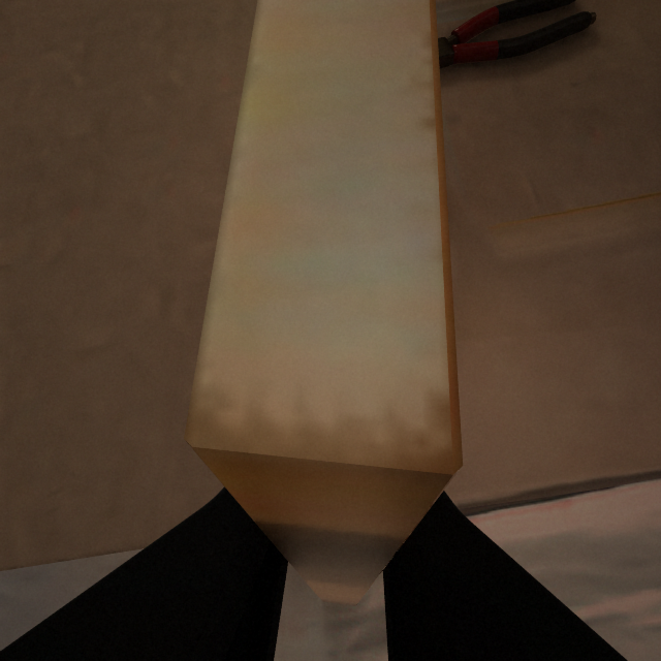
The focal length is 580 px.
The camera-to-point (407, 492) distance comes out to 0.038 metres.
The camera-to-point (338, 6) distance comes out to 0.053 metres.
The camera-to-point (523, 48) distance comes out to 0.419 metres.
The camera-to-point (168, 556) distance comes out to 0.065 metres.
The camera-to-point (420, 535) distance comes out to 0.072 metres.
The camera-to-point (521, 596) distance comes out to 0.060 metres.
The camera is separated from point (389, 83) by 0.048 metres.
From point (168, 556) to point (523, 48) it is 0.451 metres.
